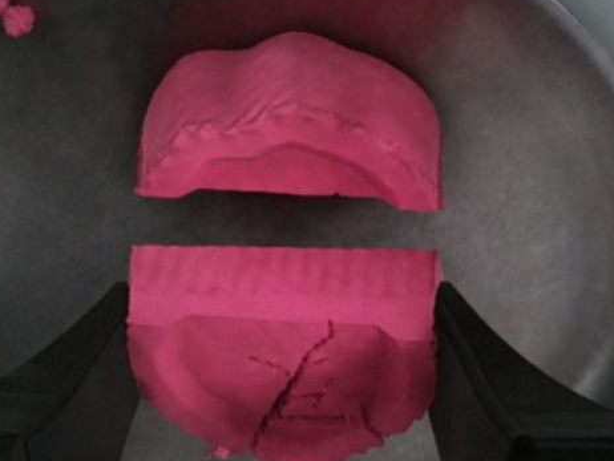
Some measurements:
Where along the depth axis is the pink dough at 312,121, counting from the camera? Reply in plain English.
Looks like 14.1 cm.
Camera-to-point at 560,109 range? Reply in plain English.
Approximately 16.5 cm.
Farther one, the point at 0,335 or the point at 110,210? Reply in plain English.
It would be the point at 0,335.
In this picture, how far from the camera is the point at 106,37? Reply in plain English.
Approximately 15.9 cm.
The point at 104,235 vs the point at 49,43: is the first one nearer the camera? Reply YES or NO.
NO
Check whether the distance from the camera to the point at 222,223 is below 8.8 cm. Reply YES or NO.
NO
